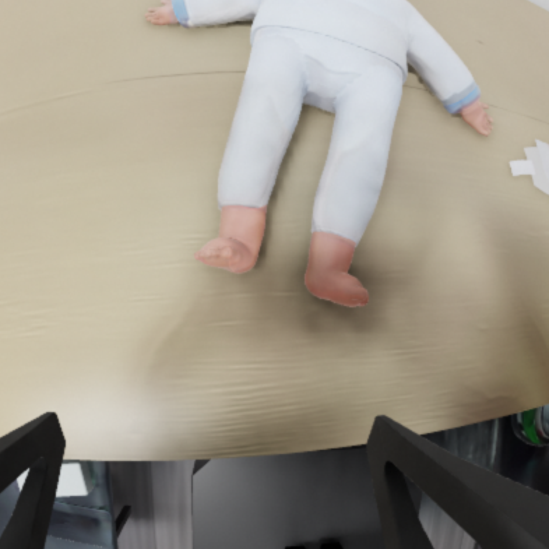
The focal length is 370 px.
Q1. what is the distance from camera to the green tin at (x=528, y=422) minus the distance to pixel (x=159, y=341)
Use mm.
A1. 597 mm

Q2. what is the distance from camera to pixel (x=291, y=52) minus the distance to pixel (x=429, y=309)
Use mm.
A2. -49 mm

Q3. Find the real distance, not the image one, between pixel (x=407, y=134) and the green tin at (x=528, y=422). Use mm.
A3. 1031 mm

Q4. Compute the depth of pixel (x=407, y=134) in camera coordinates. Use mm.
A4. 402 mm

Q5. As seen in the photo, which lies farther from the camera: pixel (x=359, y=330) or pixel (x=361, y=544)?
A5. pixel (x=361, y=544)

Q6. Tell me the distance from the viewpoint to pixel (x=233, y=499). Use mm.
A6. 736 mm

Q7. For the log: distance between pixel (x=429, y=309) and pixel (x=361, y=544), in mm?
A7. 764 mm

